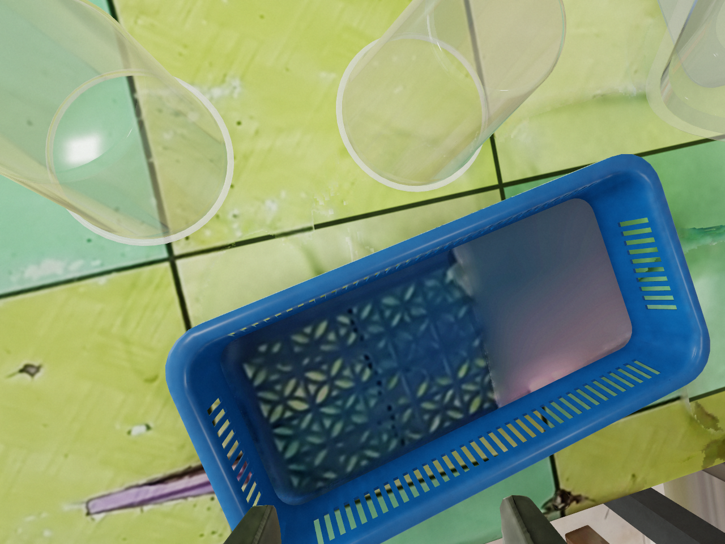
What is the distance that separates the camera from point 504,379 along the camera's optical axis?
324 millimetres

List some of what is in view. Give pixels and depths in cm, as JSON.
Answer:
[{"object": "clear round cup", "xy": [443, 119], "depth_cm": 21.4}, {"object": "blue plastic basket", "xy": [573, 297], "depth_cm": 33.2}]

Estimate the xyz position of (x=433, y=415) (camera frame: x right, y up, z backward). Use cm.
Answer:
(5.0, -10.1, -31.5)

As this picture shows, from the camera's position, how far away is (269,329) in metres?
0.29

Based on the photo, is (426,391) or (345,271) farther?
(426,391)

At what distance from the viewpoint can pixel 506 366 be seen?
12.76 inches

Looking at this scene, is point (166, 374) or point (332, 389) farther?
point (332, 389)

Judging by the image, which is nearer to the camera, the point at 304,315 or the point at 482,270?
the point at 304,315

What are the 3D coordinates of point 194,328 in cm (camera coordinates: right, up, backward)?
(-9.1, -3.1, -24.3)

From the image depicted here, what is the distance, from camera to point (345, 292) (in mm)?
294

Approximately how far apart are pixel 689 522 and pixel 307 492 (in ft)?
1.76

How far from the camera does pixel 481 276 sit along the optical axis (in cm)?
31.8

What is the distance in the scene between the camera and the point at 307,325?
297 millimetres

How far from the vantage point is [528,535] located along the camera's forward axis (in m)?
0.08

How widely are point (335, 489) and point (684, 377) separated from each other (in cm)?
24.6

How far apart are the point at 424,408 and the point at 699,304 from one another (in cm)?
19.7

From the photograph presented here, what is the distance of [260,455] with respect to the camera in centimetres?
29.4

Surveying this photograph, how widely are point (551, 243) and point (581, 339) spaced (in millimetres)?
76
